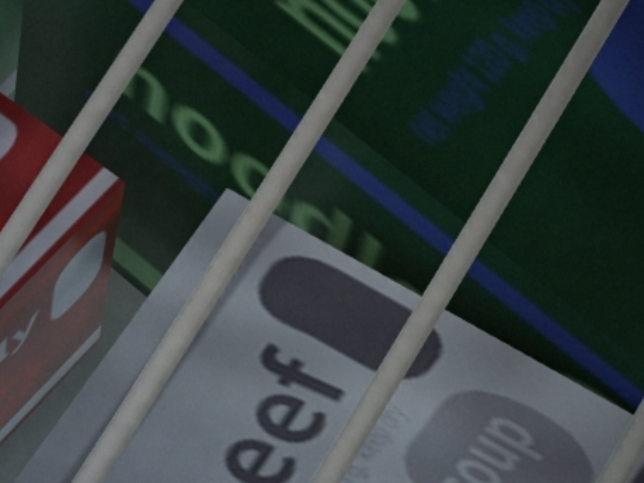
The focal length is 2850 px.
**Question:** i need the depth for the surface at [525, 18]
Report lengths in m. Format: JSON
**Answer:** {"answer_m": 0.748}

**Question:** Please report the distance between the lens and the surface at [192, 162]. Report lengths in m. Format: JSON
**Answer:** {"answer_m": 0.791}

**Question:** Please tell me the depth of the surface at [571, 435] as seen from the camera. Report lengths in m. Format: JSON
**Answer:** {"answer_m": 0.699}

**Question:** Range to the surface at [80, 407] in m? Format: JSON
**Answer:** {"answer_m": 0.683}

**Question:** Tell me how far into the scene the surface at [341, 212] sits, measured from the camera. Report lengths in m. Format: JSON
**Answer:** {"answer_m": 0.753}

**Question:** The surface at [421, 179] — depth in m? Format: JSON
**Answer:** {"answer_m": 0.719}

